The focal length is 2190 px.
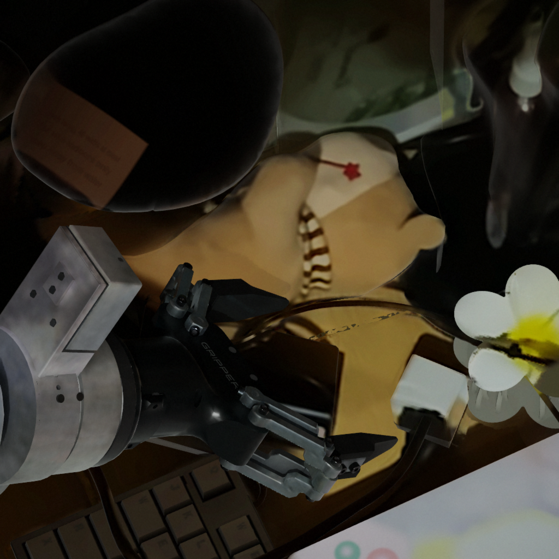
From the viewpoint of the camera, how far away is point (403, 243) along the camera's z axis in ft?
4.086

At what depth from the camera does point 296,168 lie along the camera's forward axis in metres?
1.244

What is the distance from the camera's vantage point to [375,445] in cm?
112.2

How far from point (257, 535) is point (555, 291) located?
22.3 centimetres

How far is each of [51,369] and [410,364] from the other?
0.330 metres

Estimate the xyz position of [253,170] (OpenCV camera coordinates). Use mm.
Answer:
(-15, -63, 1265)

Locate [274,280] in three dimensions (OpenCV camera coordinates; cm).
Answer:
(-0.3, 0.1, 124.2)

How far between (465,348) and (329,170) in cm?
13.8

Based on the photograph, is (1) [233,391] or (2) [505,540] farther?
(2) [505,540]

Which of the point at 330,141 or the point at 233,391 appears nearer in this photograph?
the point at 233,391

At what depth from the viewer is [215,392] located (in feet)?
3.522

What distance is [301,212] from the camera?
1.236 metres

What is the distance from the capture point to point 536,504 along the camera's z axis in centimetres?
119.2

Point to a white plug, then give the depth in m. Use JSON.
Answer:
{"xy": [438, 387], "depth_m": 1.244}

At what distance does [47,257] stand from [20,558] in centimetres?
29.9

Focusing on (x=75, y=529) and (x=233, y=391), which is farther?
(x=75, y=529)

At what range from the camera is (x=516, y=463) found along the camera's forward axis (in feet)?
3.955

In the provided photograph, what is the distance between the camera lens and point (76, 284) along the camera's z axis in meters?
0.963
